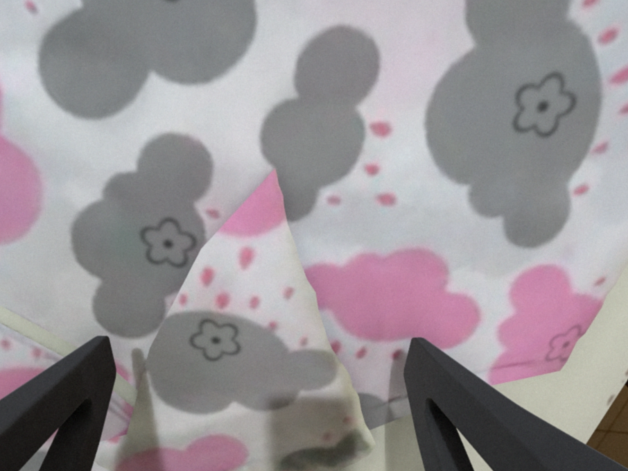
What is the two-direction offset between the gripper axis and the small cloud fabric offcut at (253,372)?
About 0 cm left and 2 cm down.
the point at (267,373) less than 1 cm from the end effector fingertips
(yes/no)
No
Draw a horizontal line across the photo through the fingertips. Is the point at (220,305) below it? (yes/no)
No.
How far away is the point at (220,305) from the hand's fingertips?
Looks like 2 cm.
